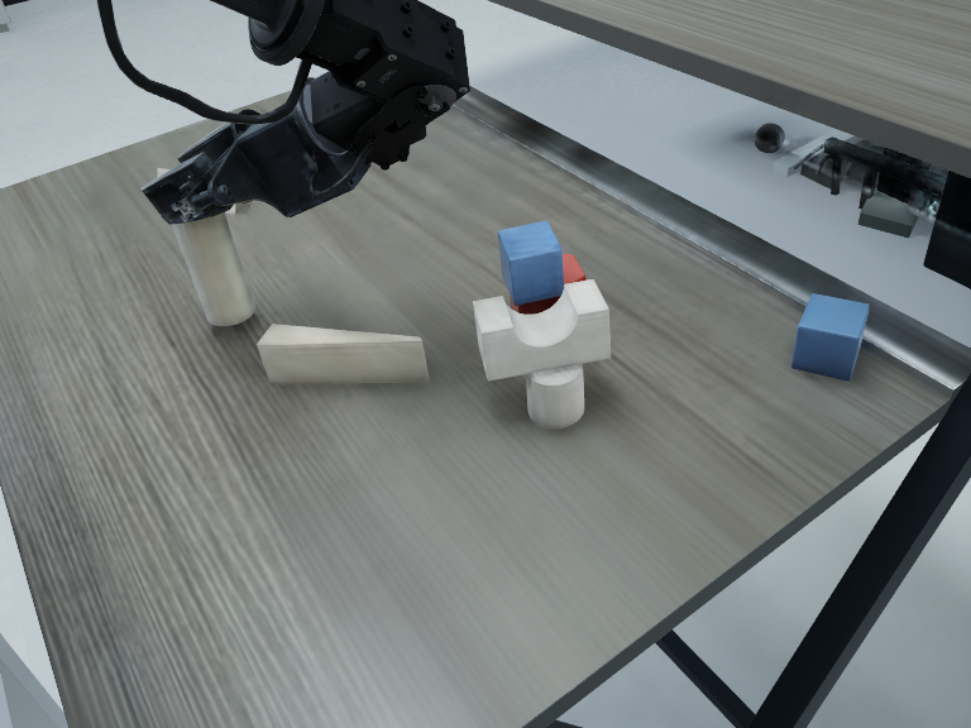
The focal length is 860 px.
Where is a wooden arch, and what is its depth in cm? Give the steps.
Position in the image: (534, 339)
Edges: (478, 341), (609, 317)
Span in the image = √((609 - 478)² + (341 - 317)²) = 133 px
Real span ≈ 6.3 cm
Depth = focal length · real span / span in the image = 860 · 6.3 / 133 = 40.7 cm
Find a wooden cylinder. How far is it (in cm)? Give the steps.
Position in the image: (561, 410)
Edges: (527, 399), (584, 395)
Span in the image = √((584 - 527)² + (399 - 395)²) = 57 px
Real span ≈ 2.8 cm
Depth = focal length · real span / span in the image = 860 · 2.8 / 57 = 42.2 cm
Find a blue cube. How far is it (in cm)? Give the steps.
Position in the image: (531, 267)
Edges: (524, 225), (540, 300)
Span in the image = √((540 - 524)² + (300 - 225)²) = 77 px
Real span ≈ 4.1 cm
Depth = focal length · real span / span in the image = 860 · 4.1 / 77 = 45.8 cm
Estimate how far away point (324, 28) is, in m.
0.347
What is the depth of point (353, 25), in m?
0.347
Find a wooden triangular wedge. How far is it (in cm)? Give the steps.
Position in the image: (369, 362)
Edges: (260, 354), (424, 352)
Span in the image = √((424 - 260)² + (354 - 352)²) = 164 px
Real span ≈ 9.1 cm
Depth = focal length · real span / span in the image = 860 · 9.1 / 164 = 47.7 cm
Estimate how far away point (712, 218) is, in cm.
55.8
